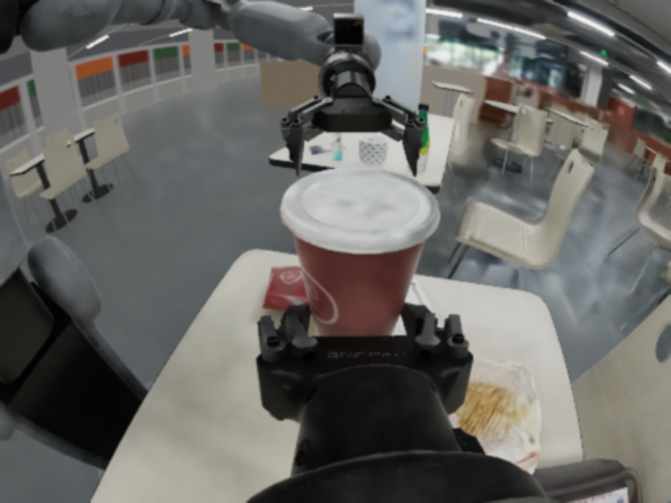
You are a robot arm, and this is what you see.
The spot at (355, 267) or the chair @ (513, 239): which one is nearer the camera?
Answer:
The spot at (355, 267) is in front.
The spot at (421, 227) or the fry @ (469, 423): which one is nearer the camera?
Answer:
The spot at (421, 227) is in front.
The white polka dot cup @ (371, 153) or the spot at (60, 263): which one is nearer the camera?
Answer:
The spot at (60, 263) is in front.
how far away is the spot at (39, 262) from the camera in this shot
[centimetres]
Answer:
Maybe 22.5 centimetres.
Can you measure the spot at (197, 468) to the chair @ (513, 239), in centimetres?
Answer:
Close to 133.6 centimetres.
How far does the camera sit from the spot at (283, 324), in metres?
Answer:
Depth: 0.157 metres.
